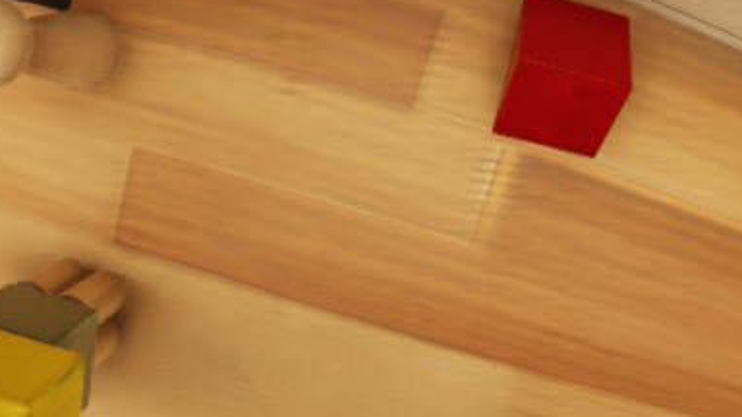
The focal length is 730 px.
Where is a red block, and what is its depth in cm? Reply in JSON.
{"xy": [557, 105], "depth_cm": 18.1}
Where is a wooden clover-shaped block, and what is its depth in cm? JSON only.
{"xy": [95, 296], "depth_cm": 18.0}
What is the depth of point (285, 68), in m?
0.187
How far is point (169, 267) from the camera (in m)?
0.199
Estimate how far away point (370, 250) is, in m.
0.201
